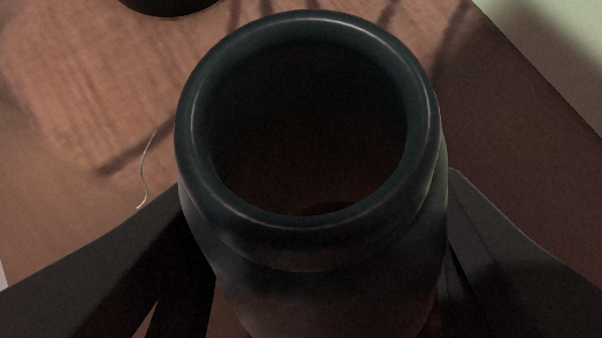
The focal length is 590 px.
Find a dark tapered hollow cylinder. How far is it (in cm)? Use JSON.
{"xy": [287, 79], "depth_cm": 8.2}
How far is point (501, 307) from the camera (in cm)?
7.4
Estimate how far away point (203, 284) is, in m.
0.104
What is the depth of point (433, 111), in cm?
6.4
